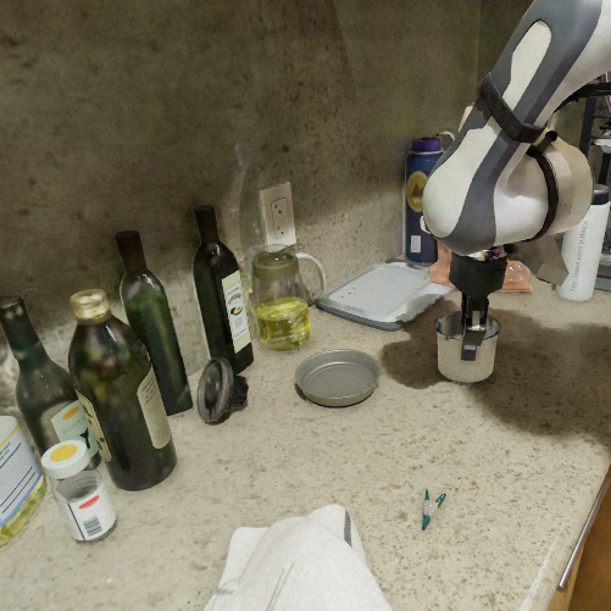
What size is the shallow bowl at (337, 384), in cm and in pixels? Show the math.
True size ~ 12.9 cm
Edges: (295, 378), (378, 378)
Size in pixels = 378 - 295 = 83 px
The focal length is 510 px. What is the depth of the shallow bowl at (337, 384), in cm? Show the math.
Depth = focal length * true size / size in pixels = 510 * 12.9 / 83 = 79.3 cm
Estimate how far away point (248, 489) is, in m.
0.625
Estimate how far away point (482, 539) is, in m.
0.552
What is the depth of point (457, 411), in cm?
74.2
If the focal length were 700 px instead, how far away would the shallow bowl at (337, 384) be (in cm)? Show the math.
Depth = focal length * true size / size in pixels = 700 * 12.9 / 83 = 108.8 cm
